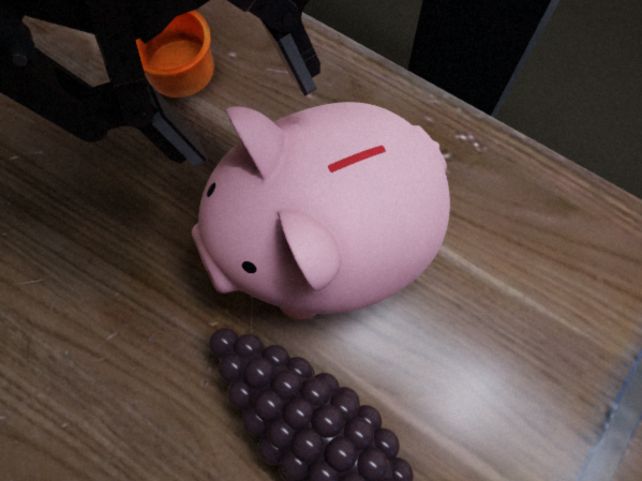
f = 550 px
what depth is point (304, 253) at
Approx. 9.5 in.

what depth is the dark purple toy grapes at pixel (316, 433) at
Approx. 11.2 in.

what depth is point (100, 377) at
Approx. 13.9 in.

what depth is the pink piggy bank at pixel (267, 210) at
Approx. 10.5 in.

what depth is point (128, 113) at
Approx. 8.8 in.

